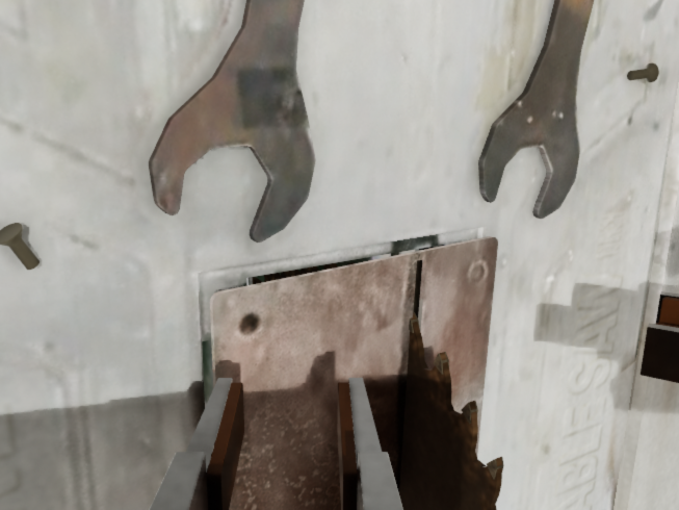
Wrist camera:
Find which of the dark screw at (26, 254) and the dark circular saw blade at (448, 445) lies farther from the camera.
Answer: the dark circular saw blade
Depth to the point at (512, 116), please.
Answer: 27.9cm
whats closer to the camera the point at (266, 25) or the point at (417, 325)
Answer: the point at (266, 25)
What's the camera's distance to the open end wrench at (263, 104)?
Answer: 22.0cm
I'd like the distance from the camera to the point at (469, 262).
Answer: 27.8cm
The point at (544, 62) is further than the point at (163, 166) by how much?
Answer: 7.5cm
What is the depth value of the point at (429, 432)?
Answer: 26.6cm
